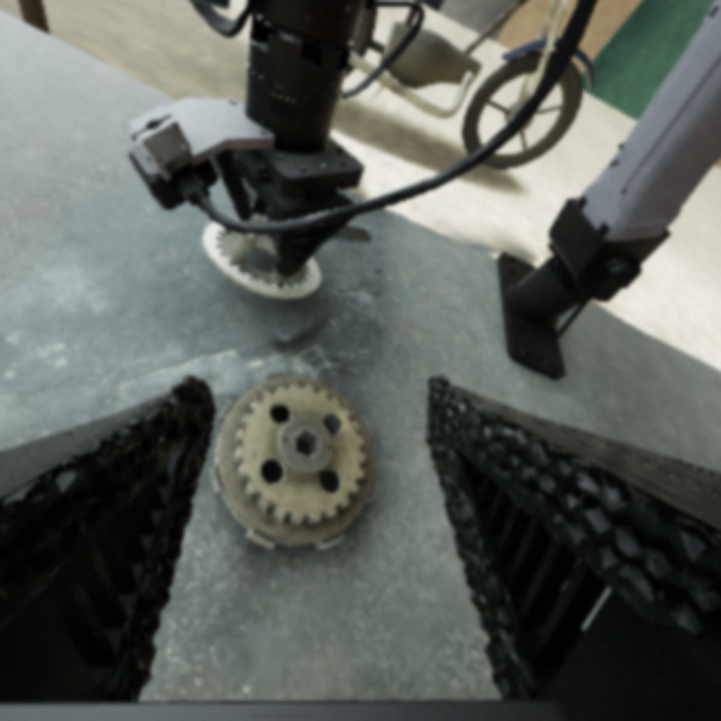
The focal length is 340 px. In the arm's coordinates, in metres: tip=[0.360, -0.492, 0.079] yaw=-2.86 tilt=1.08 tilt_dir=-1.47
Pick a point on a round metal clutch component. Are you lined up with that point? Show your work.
Round metal clutch component: at (239, 501)
Where the gripper would land, going straight down: (243, 486)
Gap right in the picture: about 0.000 m
Gap up in the picture: about -0.008 m
Picture right, in the arm's axes = (cos(yaw), sin(yaw)) = (cos(-2.86), sin(-2.86)) = (-0.961, -0.278)
Picture up, in the arm's axes = (-sin(yaw), cos(yaw)) = (0.278, -0.961)
Move = gap right * picture right + gap up * picture up = 0.000 * (-0.961, -0.278) + (-0.008) * (0.278, -0.961) = (-0.002, 0.008) m
Target = tip + move = (0.360, -0.492) + (-0.002, 0.008) = (0.358, -0.484) m
Length of the move = sqrt((-0.002)^2 + 0.008^2) = 0.008 m
Lined up (within 0.02 m)? 0.008 < 0.02, so yes
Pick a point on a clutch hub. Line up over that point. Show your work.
Clutch hub: at (297, 489)
Where the gripper would land, going straight down: (243, 486)
Gap right in the picture: about 0.033 m
Gap up in the picture: about -0.001 m
Picture right, in the arm's axes = (cos(yaw), sin(yaw)) = (cos(-2.86), sin(-2.86)) = (-0.961, -0.278)
Picture up, in the arm's axes = (-sin(yaw), cos(yaw)) = (0.278, -0.961)
Move = gap right * picture right + gap up * picture up = 0.033 * (-0.961, -0.278) + (-0.001) * (0.278, -0.961) = (-0.032, -0.008) m
Target = tip + move = (0.360, -0.492) + (-0.032, -0.008) = (0.328, -0.500) m
Length of the move = sqrt((-0.032)^2 + (-0.008)^2) = 0.033 m
Lined up to begin with (within 0.02 m)? 0.033 >= 0.02, so no
